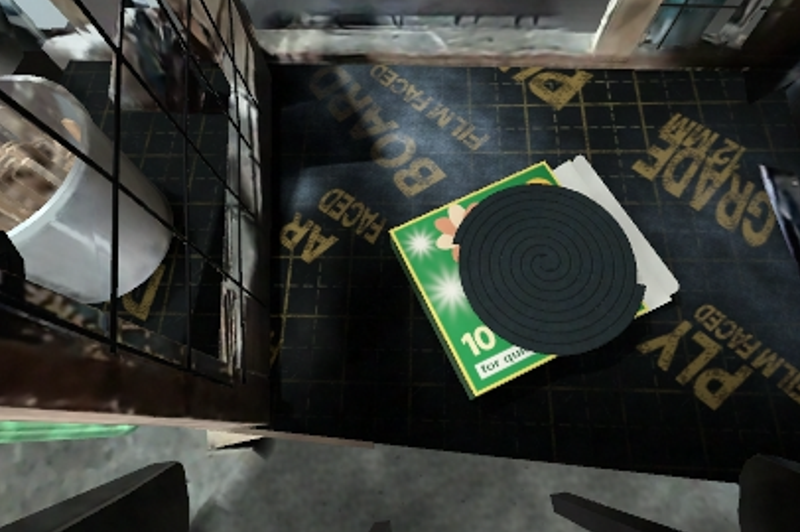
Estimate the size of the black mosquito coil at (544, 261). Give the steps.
Physical size ≈ 13.0 cm
Edge pixels: (518, 185), (577, 354)
Size in pixels = sqrt((577 - 518)^2 + (354 - 185)^2) = 179 px
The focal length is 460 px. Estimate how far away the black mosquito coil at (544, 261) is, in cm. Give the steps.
Distance from the camera = focal length * physical size / size in pixels = 460 * 13.0 / 179 = 33.4 cm
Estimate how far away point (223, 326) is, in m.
0.323
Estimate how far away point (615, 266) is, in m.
0.324
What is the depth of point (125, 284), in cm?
37.0
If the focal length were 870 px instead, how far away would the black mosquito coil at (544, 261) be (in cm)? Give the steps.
Distance from the camera = focal length * physical size / size in pixels = 870 * 13.0 / 179 = 63.2 cm
